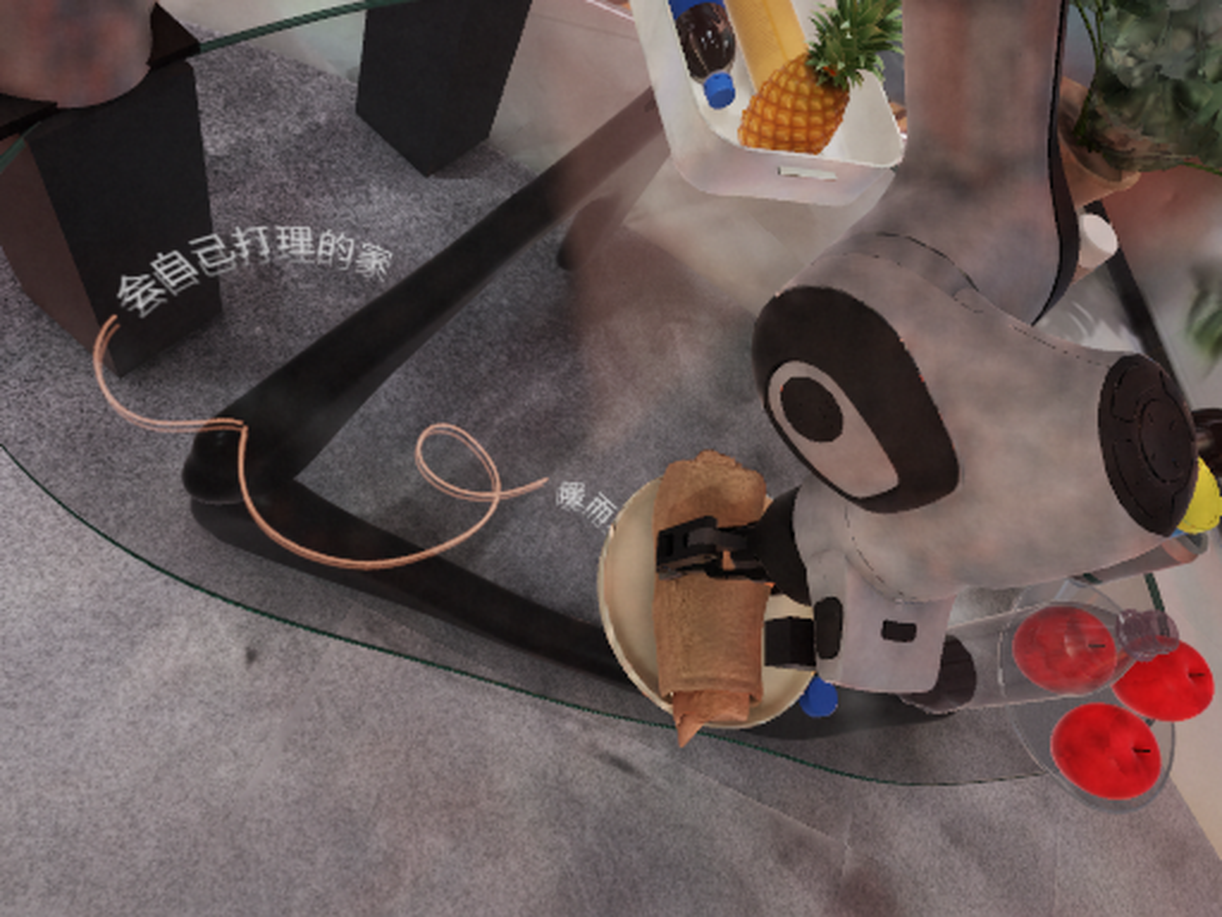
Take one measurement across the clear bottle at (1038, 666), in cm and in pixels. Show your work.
Real size ~ 6.3 cm
Edges: (1031, 606), (1042, 699)
Size in the image = sqrt((1042 - 1031)**2 + (699 - 606)**2) = 94 px
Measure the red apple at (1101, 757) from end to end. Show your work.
Real size ~ 7.7 cm
Edges: (1074, 785), (1140, 719)
Size in the image = sqrt((1140 - 1074)**2 + (785 - 719)**2) = 93 px
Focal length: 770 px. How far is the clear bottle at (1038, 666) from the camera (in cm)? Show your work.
Depth = focal length * real size / size in the image = 770 * 6.3 / 94 = 51.6 cm
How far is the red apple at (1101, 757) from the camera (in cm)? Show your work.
Depth = focal length * real size / size in the image = 770 * 7.7 / 93 = 63.8 cm
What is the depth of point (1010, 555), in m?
0.317
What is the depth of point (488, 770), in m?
0.870
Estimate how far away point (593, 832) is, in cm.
88.8
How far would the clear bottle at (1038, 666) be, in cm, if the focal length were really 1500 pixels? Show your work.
Depth = focal length * real size / size in the image = 1500 * 6.3 / 94 = 100.5 cm
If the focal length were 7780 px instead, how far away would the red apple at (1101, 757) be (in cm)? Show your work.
Depth = focal length * real size / size in the image = 7780 * 7.7 / 93 = 644.2 cm
